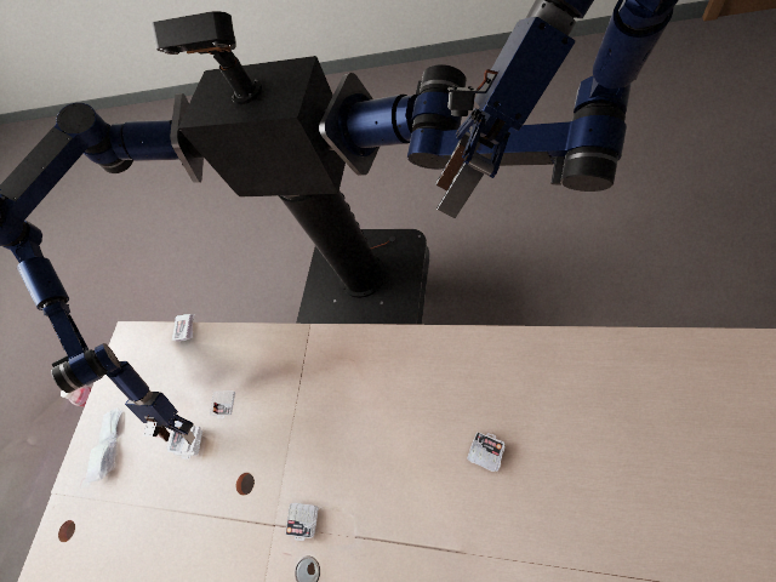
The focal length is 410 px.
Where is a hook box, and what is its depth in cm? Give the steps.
Pixel: (481, 450)
Opposite edges: (471, 445), (500, 455)
Size in the image = √((500 − 471)² + (455 − 445)²) = 31 px
Actual size ≈ 6.6 cm
Distance = focal length × actual size ÷ size in the image = 410 × 6.6 ÷ 31 = 87.3 cm
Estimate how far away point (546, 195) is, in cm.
206.6
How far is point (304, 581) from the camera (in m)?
0.931
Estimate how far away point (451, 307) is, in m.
1.932
